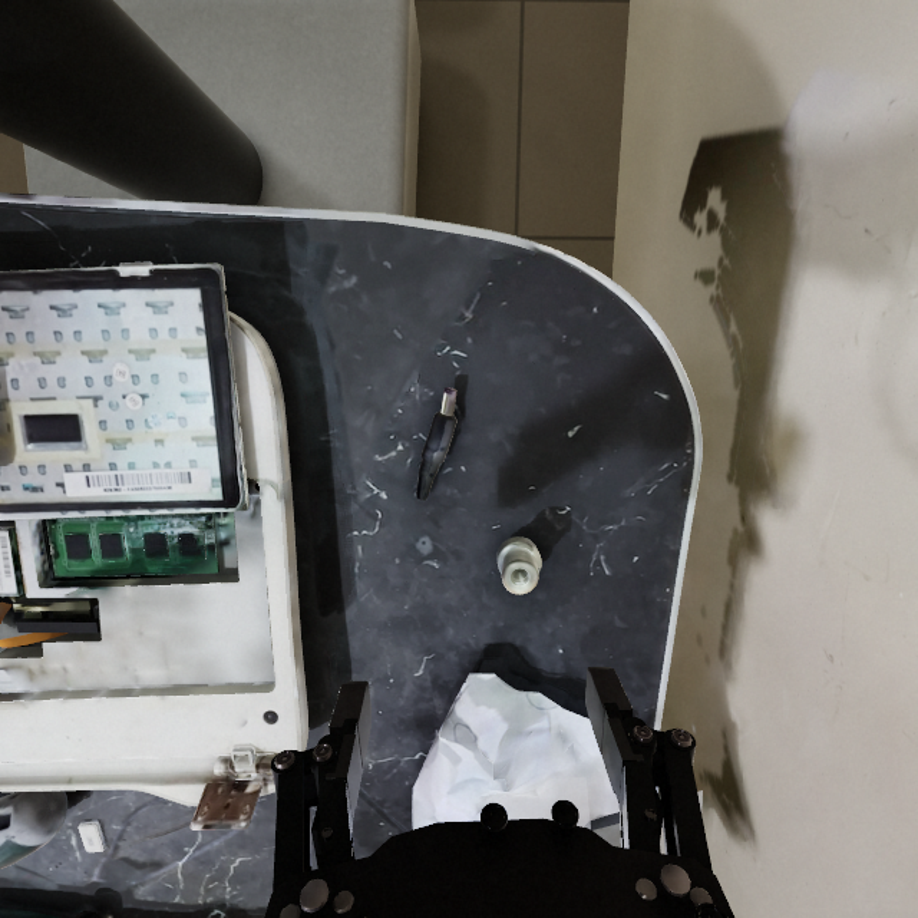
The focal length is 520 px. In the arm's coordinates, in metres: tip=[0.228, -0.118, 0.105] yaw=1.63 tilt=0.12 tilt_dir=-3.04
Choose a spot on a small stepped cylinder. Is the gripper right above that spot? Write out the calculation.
Small stepped cylinder: pixel (519, 562)
Spot straight below the gripper: (471, 585)
Gap right in the image ~ 0.020 m
Gap up in the image ~ 0.022 m
Image right, in the arm's axes = (cos(yaw), sin(yaw)) = (cos(1.63), sin(1.63)) = (-0.059, 0.998)
Image up, in the arm's axes = (-sin(yaw), cos(yaw)) = (-0.998, -0.059)
Move = gap right * image right + gap up * image up = 0.020 * (-0.059, 0.998) + 0.022 * (-0.998, -0.059) = (-0.023, 0.019) m
Goal = tip + move = (0.228, -0.118) + (-0.023, 0.019) = (0.205, -0.099) m
Distance to move = sqrt((-0.023)**2 + 0.019**2) = 0.030 m
Lined up (within 0.02 m)? 0.030 >= 0.02, so no
